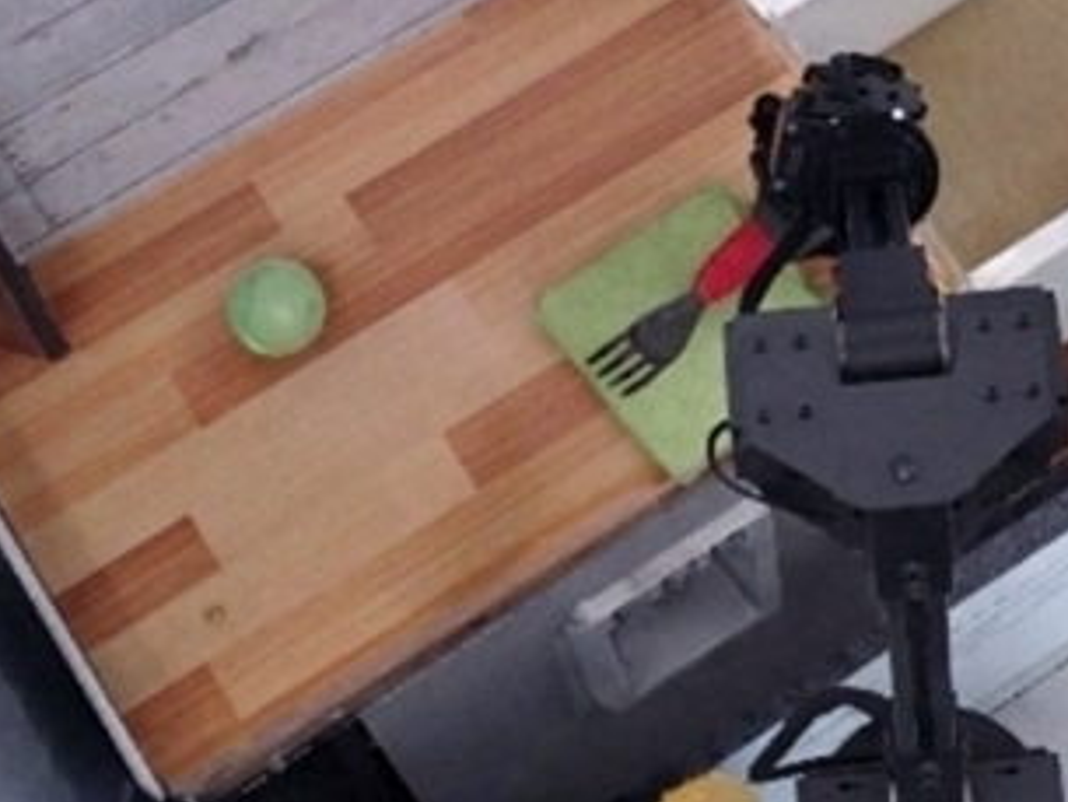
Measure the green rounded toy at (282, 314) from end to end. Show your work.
True size ≈ 4.1 cm
Edge pixels: (242, 273), (311, 343)
Size in pixels = √((311 - 242)² + (343 - 273)²) = 98 px
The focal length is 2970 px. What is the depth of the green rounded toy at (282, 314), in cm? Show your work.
Depth = focal length · true size / size in pixels = 2970 · 4.1 / 98 = 124.3 cm
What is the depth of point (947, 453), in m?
0.868
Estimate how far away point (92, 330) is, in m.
1.287
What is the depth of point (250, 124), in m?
1.315
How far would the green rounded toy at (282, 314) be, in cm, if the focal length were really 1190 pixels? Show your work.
Depth = focal length · true size / size in pixels = 1190 · 4.1 / 98 = 49.8 cm
